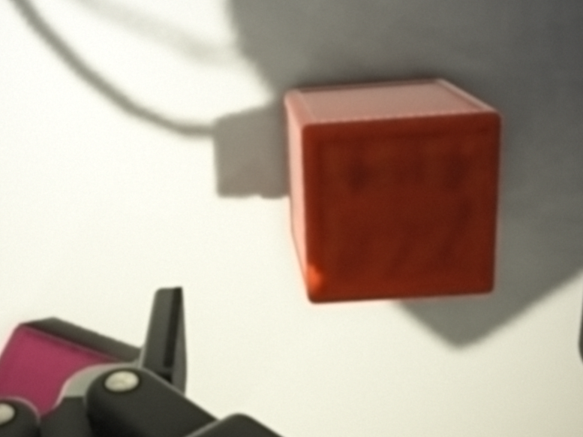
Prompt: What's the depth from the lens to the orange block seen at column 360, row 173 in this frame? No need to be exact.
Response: 19 centimeters

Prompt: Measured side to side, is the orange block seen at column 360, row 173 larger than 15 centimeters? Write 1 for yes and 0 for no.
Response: 0

